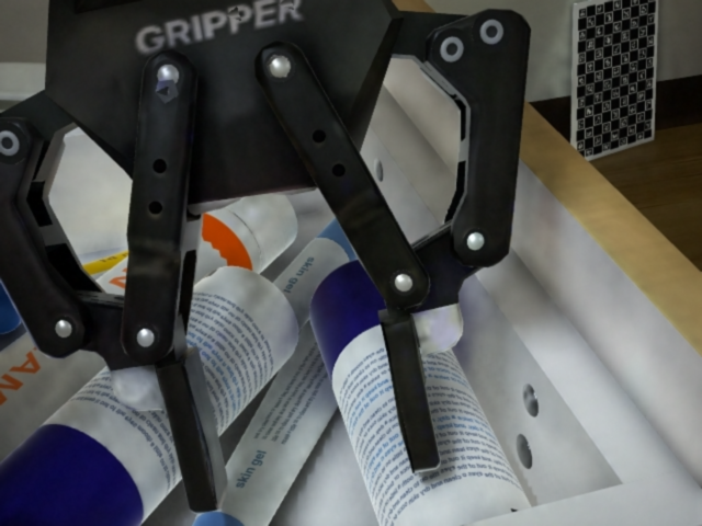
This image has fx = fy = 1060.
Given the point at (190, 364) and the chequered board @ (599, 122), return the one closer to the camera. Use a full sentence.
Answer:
Looking at the point at (190, 364) and the chequered board @ (599, 122), the camera sits closer to the point at (190, 364).
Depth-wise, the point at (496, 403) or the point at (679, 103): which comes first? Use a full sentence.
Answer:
Out of the point at (496, 403) and the point at (679, 103), closest to the camera is the point at (496, 403).
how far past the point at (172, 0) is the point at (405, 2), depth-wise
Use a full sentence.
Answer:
The point at (405, 2) is farther from the camera than the point at (172, 0) by 0.158 m.
